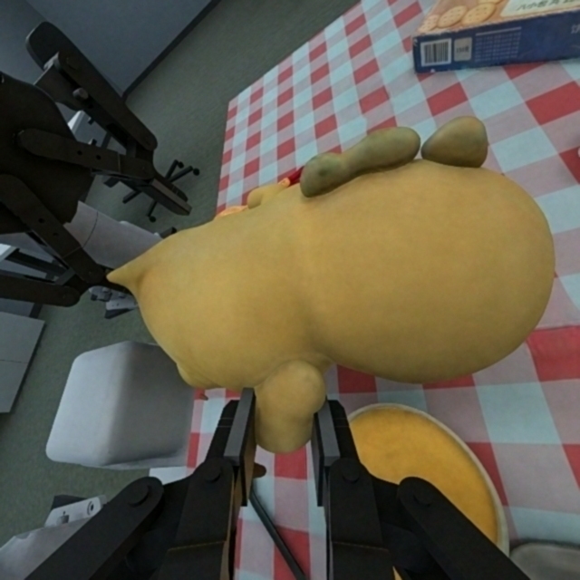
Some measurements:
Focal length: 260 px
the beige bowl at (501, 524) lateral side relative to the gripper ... right
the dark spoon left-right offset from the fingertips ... right: 5 millimeters
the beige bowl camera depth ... 148 millimeters
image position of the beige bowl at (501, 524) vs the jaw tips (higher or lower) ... lower
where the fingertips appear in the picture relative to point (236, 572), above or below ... above
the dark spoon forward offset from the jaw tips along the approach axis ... 64 millimeters
